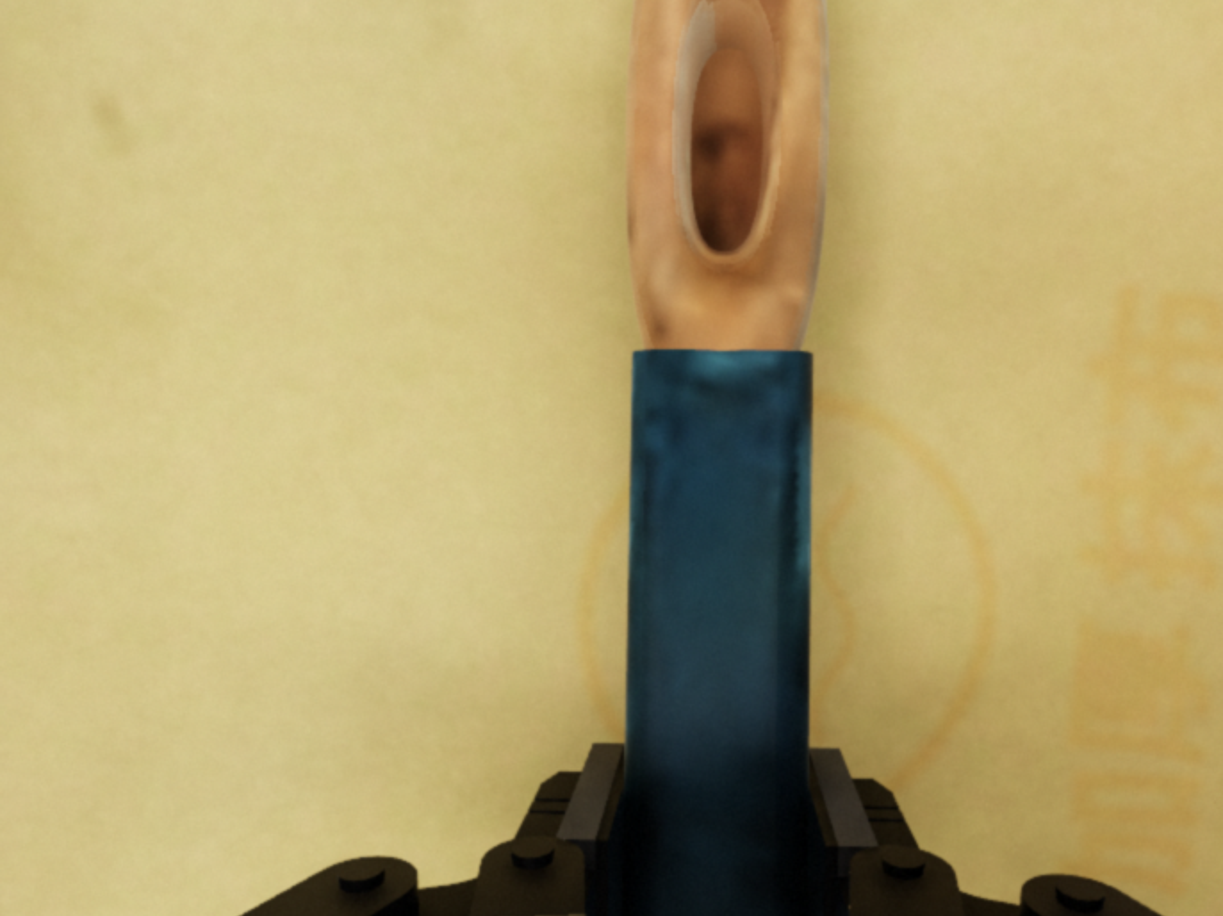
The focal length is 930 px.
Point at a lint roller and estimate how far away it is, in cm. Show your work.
Pixel: (749, 453)
Endpoints: (631, 425), (812, 426)
Size in the image = √((812 − 631)² + (426 − 425)²) = 181 px
Real size ≈ 2.6 cm
Distance = focal length × real size / size in the image = 930 × 2.6 / 181 = 13.4 cm
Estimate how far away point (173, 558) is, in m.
0.161
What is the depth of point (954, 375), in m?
0.156
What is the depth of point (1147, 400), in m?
0.156
